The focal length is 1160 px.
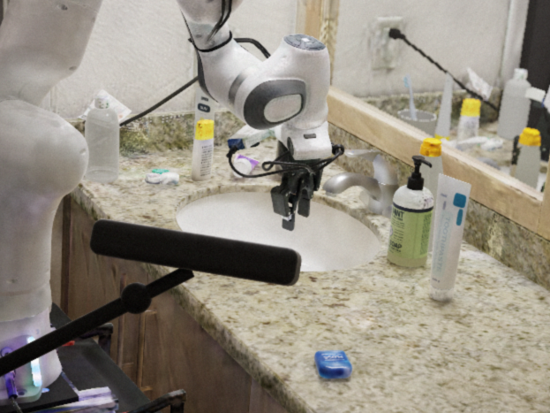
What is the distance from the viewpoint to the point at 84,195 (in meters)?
2.16

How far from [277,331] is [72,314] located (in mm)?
815

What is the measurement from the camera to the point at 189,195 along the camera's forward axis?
2179mm

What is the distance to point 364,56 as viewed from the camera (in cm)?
229.9

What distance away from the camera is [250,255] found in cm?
92.2

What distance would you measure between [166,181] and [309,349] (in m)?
0.69

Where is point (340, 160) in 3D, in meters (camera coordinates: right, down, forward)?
(0.135, -0.095, 2.393)

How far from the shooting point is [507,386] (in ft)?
5.13

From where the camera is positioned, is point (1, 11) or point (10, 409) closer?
point (10, 409)

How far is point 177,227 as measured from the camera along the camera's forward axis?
6.626 feet

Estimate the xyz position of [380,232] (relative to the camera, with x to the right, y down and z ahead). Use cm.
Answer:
(18.7, 4.6, 206.8)

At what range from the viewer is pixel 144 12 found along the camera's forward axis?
7.571 ft

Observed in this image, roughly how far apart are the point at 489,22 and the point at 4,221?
2.986 feet

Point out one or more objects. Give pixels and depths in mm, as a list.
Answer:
- green soap bottle (410, 225): 1896 mm
- black power cord (154, 107): 2285 mm
- white tube (442, 254): 1782 mm
- tap (381, 192): 2136 mm
- clear bottle (98, 127): 2164 mm

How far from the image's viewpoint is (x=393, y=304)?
1.78 m

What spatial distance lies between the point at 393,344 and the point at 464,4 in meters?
0.67

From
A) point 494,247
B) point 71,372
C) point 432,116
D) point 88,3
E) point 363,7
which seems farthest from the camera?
point 363,7

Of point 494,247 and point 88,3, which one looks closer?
point 88,3
